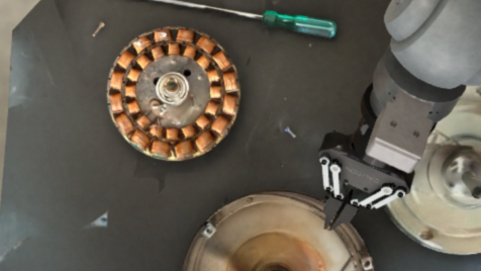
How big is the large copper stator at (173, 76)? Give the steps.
True size ≈ 14.7 cm
Edge pixels: (173, 26), (173, 160)
Apparent size = 160 - 26 = 134 px
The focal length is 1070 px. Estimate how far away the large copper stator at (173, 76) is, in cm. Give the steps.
Depth = focal length · true size / apparent size = 1070 · 14.7 / 134 = 117.4 cm
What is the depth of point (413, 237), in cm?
114.4
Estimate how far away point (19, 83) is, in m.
1.222
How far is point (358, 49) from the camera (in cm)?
120.5
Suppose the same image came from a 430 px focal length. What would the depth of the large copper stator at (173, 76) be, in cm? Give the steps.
Depth = focal length · true size / apparent size = 430 · 14.7 / 134 = 47.2 cm
